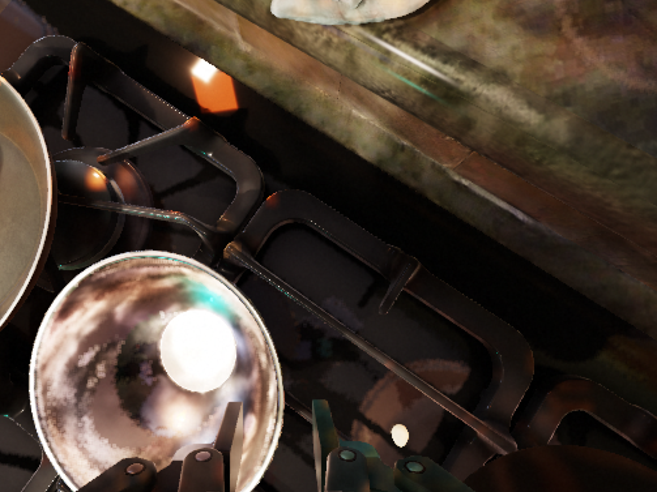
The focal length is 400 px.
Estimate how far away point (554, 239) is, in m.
0.296
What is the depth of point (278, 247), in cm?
30.2
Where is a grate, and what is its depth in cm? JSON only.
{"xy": [495, 439], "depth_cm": 22.0}
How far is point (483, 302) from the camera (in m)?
0.286
